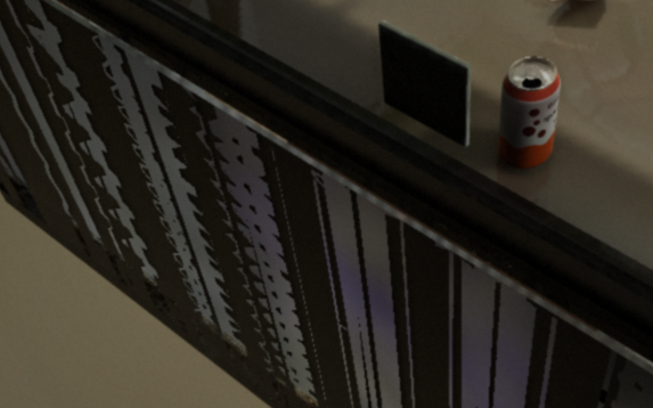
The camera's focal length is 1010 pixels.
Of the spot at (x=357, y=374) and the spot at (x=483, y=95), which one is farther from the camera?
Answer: The spot at (x=357, y=374) is further.
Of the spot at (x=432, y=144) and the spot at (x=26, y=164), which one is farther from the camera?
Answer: The spot at (x=26, y=164) is further.
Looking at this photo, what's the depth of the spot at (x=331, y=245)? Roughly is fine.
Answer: 1.3 m from the camera.
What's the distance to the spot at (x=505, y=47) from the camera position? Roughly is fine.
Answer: Roughly 1.2 m from the viewpoint.
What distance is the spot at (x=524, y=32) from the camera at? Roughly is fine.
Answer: Depth: 1.2 m.
